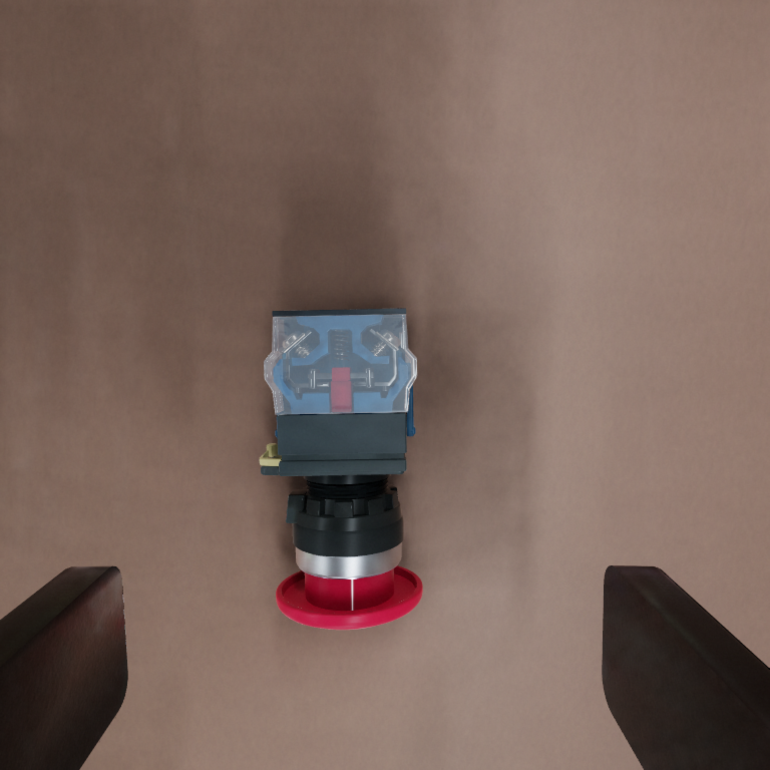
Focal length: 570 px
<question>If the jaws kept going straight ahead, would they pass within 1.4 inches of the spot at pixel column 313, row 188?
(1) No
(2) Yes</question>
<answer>(1)</answer>
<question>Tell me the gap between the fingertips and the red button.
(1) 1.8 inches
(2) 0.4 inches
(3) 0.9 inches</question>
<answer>(1)</answer>
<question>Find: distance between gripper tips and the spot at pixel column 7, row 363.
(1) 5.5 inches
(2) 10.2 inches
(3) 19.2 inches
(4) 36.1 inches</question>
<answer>(1)</answer>
